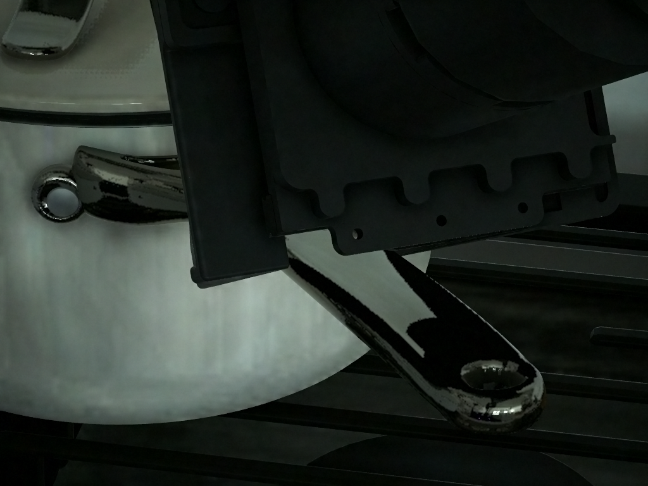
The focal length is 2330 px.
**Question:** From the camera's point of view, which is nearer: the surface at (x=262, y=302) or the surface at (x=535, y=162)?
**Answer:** The surface at (x=535, y=162).

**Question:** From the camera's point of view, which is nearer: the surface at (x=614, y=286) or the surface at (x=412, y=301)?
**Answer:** The surface at (x=412, y=301).

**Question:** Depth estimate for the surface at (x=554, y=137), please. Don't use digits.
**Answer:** Fifty-two centimetres.

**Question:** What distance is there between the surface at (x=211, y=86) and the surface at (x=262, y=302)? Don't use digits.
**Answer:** Seventeen centimetres.

